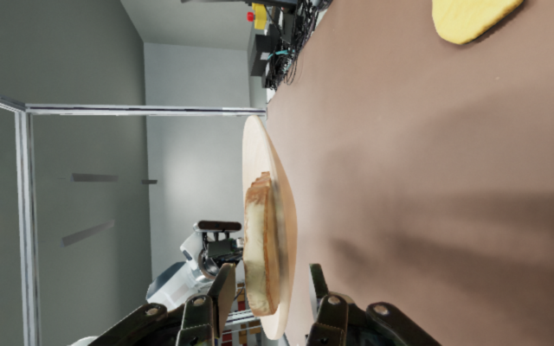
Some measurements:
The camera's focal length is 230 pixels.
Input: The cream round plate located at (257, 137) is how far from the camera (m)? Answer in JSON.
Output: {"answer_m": 0.346}
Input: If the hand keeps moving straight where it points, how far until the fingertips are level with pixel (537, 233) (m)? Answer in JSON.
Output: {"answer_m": 0.061}
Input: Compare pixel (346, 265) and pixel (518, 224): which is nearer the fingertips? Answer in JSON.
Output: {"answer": "pixel (518, 224)"}
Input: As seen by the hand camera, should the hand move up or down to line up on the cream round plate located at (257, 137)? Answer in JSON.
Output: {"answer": "up"}
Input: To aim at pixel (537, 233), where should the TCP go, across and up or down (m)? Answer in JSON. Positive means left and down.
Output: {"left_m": -0.232, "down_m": -0.013}
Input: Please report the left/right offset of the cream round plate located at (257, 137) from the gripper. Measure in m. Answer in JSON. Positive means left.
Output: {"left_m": 0.035}
